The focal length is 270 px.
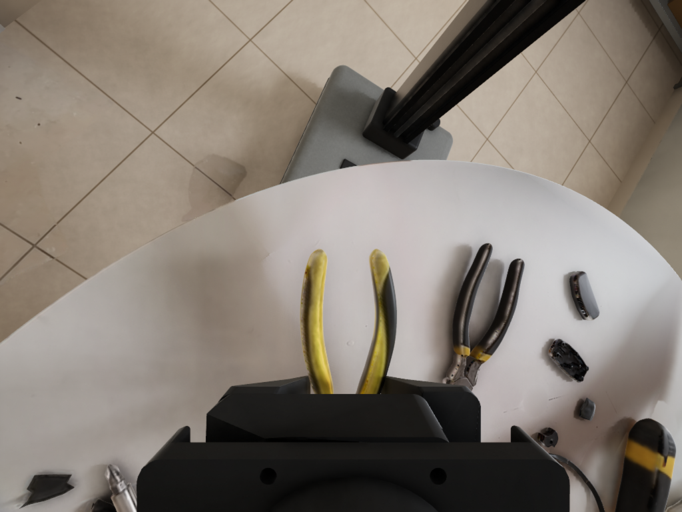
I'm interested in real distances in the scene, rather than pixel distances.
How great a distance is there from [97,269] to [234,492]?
3.377 ft

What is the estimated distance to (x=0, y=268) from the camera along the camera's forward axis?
75.2cm

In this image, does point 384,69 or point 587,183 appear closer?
point 384,69

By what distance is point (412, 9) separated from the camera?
1120mm

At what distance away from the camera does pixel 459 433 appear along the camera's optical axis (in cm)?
9.3

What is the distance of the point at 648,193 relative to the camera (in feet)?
4.30

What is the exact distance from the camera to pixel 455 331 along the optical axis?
219 mm

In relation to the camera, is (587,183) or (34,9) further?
(587,183)

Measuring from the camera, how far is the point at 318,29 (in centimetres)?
100.9

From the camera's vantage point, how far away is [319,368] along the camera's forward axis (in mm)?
147

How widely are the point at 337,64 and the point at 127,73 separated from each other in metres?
0.69

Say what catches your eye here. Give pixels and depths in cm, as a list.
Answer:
- yellow handled cutting pliers [382,272]: 14.6 cm
- black cord [585,477]: 26.4 cm
- black handled pliers [491,339]: 22.4 cm

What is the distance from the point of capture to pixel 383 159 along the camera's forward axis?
85.7 centimetres

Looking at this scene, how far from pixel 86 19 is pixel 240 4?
46.3 cm

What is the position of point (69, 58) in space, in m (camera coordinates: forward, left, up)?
(0.800, 0.801, 0.583)

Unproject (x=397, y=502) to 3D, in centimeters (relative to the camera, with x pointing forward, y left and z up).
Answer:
(5.9, -1.2, -5.4)

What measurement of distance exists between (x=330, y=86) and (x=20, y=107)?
0.88 m

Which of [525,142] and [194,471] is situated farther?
[525,142]
